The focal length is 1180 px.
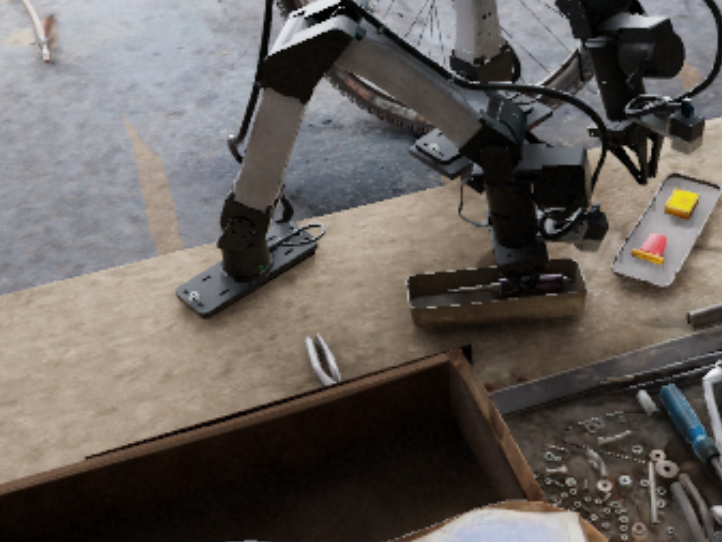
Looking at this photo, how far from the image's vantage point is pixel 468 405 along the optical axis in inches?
46.27

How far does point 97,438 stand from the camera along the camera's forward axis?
1.446m

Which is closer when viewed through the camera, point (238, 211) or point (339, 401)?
point (339, 401)

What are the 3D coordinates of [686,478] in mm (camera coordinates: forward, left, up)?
(1315, -363, -232)

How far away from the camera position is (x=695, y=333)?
1482mm

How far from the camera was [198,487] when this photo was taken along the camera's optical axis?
1207mm

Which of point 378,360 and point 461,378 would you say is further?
point 378,360

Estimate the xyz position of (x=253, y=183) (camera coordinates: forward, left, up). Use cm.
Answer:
(148.0, 13.3, 11.0)

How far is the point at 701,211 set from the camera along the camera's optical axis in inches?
64.64

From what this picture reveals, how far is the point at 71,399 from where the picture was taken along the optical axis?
58.86 inches

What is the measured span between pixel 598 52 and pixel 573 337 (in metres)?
0.361

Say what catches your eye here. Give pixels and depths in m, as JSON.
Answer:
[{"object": "silver wrenches", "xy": [714, 378], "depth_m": 1.403}]

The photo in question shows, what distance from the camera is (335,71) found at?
2039mm

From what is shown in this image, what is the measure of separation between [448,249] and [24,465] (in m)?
0.614

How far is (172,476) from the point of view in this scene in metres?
1.186

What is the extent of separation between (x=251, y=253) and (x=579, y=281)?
432 mm

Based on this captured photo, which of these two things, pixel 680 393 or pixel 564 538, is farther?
pixel 680 393

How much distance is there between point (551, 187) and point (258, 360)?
43.4 cm
